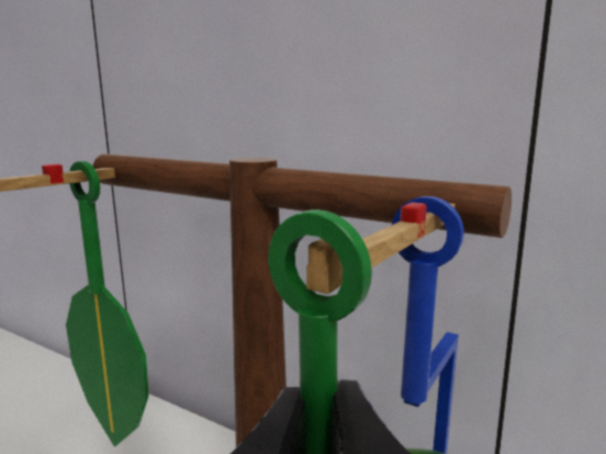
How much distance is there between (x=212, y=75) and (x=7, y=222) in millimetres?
407

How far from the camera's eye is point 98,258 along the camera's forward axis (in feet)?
0.948

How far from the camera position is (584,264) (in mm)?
270

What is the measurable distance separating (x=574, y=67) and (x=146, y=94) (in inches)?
13.87

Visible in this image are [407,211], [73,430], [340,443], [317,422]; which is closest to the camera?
[340,443]

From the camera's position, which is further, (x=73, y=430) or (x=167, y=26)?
(x=73, y=430)

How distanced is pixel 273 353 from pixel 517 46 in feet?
0.741

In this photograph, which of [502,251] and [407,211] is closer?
[407,211]

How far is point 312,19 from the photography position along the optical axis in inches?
13.24

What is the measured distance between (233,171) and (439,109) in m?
0.148

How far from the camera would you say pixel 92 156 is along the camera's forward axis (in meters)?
0.504

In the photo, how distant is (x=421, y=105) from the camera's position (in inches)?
12.06

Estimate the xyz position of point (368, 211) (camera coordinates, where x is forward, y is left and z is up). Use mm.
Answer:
(198, -28, 7)

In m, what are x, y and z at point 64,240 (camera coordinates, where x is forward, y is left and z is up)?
(0.568, 0.281, -0.016)

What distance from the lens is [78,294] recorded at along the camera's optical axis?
307 mm

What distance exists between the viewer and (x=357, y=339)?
1.218 feet

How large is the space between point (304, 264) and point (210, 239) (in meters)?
0.103

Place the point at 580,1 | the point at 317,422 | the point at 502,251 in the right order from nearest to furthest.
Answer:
the point at 317,422
the point at 580,1
the point at 502,251

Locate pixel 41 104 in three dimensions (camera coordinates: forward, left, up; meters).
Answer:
(0.535, 0.288, 0.135)

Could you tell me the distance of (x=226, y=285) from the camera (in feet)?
1.436

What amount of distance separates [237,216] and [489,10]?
193mm

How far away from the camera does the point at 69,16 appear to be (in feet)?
1.566

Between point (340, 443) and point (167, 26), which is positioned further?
point (167, 26)
